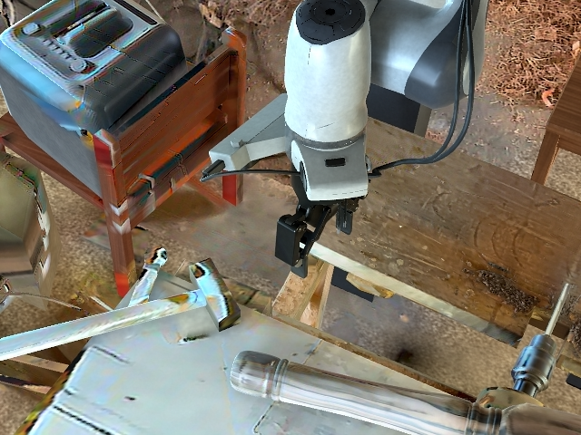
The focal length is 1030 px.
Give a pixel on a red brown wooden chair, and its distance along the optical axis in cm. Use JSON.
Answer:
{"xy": [184, 129], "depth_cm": 218.2}

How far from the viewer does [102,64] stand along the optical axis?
201.4cm

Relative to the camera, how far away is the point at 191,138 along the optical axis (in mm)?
2266

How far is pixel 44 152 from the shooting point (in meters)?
2.250

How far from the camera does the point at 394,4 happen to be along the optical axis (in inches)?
41.89

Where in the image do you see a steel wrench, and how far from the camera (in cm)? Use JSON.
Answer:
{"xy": [154, 258], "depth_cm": 147.9}

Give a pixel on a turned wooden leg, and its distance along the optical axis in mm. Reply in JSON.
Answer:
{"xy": [426, 407], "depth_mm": 1277}

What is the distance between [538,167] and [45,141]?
107.5cm

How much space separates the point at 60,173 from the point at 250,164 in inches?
46.03

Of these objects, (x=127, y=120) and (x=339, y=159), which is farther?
(x=127, y=120)

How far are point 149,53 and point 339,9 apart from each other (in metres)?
1.106

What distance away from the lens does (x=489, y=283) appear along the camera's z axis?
5.069 ft

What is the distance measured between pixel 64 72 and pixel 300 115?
106.4cm

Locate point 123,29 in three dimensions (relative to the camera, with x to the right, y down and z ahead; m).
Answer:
(-0.336, -0.380, 2.072)

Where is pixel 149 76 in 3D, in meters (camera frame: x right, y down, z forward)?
(-0.283, -0.283, 2.057)

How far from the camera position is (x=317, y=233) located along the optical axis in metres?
1.169

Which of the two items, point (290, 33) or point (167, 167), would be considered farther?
point (167, 167)

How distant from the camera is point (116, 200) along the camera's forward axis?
207.1cm

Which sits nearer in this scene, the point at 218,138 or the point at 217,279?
the point at 217,279

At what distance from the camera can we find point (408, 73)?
1.049m

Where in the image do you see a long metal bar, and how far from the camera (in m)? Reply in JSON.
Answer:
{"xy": [57, 334], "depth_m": 1.384}
